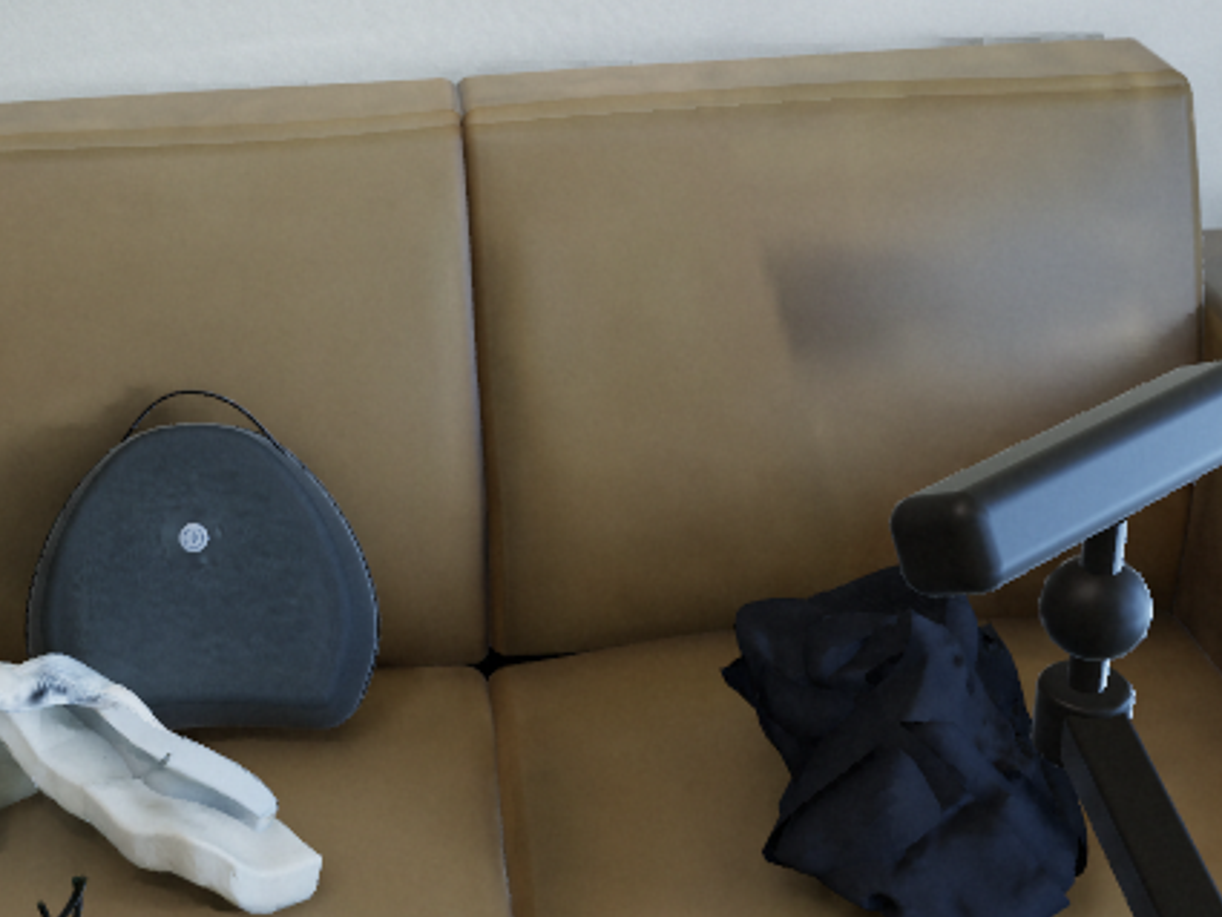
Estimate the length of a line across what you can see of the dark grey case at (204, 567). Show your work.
Real size ≈ 26.3 cm
Edges: (69, 499), (376, 653)
Apparent size = √((376 − 69)² + (653 − 499)²) = 343 px
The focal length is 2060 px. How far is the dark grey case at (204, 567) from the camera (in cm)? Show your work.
Depth = focal length × real size ÷ apparent size = 2060 × 26.3 ÷ 343 = 158.0 cm
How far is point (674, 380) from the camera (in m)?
1.607
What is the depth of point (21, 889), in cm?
141.4
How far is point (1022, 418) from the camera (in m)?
1.621
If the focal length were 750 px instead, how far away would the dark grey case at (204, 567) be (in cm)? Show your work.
Depth = focal length × real size ÷ apparent size = 750 × 26.3 ÷ 343 = 57.5 cm
